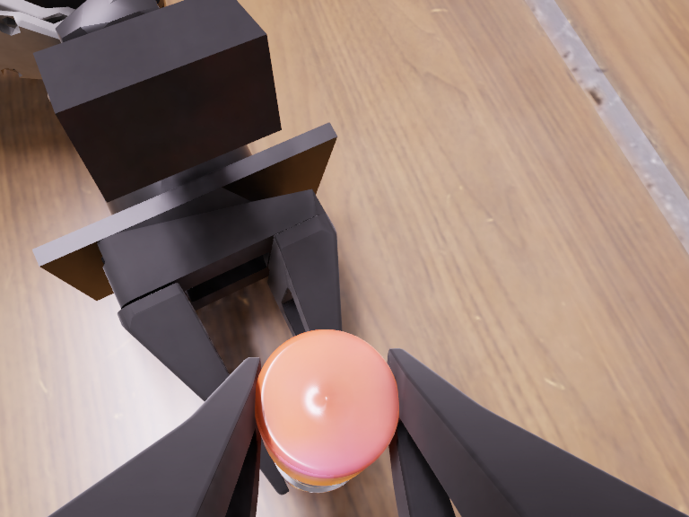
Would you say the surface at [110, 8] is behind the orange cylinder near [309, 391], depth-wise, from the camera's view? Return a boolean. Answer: True
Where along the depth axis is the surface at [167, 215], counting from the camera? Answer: 0.164 meters
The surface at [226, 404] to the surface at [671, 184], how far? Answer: 0.292 meters
